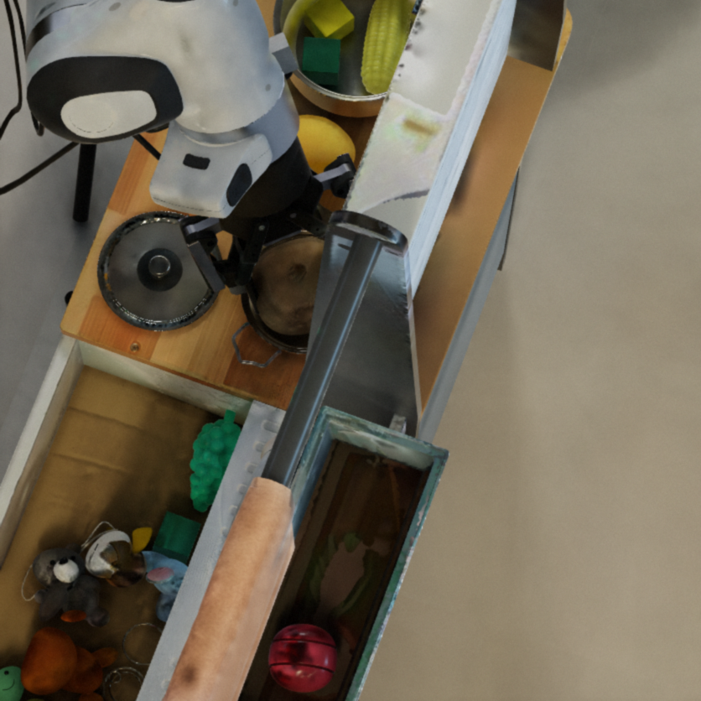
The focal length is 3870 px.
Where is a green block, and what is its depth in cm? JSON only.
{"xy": [327, 53], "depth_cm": 308.6}
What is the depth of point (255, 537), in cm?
248.2
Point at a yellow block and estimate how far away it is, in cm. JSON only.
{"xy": [325, 24], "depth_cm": 309.3}
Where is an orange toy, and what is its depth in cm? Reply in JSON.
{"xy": [46, 672], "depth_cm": 300.0}
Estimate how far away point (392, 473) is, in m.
2.889
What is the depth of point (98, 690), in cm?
305.7
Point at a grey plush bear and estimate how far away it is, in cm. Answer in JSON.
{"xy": [59, 563], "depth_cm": 303.7}
